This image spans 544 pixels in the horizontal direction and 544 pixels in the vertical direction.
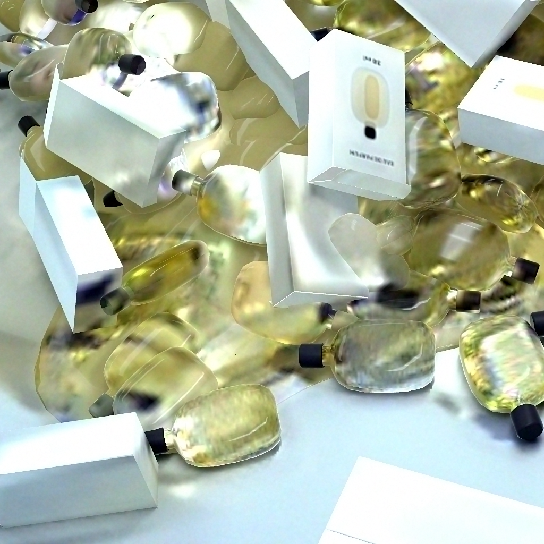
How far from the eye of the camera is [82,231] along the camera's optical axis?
69.0cm

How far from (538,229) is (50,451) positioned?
1.040 feet

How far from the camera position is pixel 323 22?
75.7 centimetres

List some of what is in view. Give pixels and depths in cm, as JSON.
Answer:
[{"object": "perfume bottle", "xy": [247, 418], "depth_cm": 62.2}, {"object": "white box", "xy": [35, 490], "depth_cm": 60.2}]

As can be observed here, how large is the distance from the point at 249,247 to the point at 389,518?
0.36 metres

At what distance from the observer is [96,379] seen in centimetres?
68.9

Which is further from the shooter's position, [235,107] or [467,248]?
[235,107]

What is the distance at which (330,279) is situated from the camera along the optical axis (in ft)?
2.14

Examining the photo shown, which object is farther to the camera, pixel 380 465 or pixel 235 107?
pixel 235 107

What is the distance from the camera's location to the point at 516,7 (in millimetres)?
657

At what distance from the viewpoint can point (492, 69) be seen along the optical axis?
67.3 cm

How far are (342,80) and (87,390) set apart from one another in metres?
0.24

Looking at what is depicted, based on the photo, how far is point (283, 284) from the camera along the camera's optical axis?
65.0 centimetres

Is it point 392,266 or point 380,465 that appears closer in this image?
point 380,465

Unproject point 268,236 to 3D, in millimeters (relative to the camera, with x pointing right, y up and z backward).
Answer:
(-2, 21, -674)

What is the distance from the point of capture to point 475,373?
2.033 ft

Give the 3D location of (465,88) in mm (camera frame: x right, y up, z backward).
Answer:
(122, 115, -700)

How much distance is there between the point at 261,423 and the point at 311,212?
0.430ft
